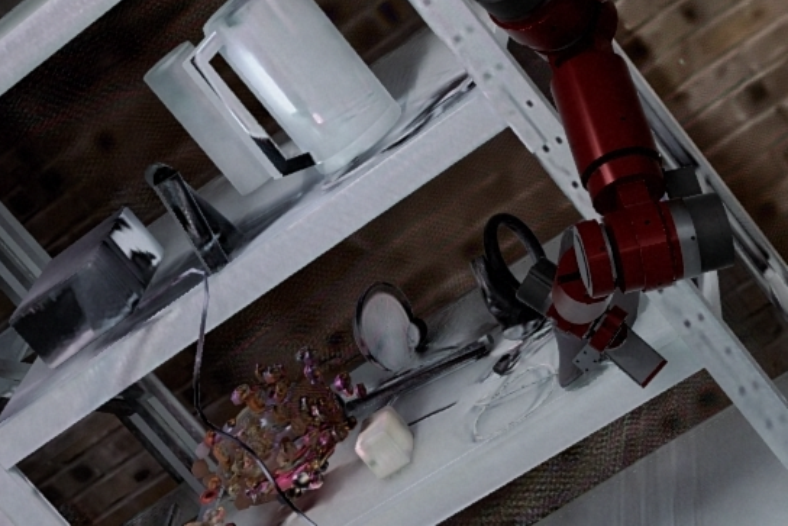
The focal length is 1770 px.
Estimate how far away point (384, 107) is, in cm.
240.1
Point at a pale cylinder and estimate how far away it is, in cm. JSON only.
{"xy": [267, 57], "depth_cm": 235.1}
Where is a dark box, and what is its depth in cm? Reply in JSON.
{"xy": [54, 318], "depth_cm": 256.6}
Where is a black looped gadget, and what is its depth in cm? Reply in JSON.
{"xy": [501, 306], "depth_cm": 264.3}
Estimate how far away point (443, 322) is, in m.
2.954
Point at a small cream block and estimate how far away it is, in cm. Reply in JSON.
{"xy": [378, 435], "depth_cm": 254.9}
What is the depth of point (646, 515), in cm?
290.3
